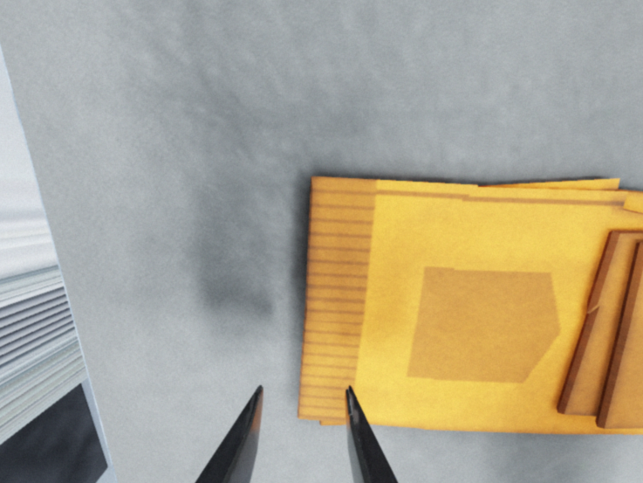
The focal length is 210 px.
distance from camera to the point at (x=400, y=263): 11.0cm
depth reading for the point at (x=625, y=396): 11.7cm
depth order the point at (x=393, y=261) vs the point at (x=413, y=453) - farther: The point at (x=413, y=453)
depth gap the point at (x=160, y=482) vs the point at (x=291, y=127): 4.1cm
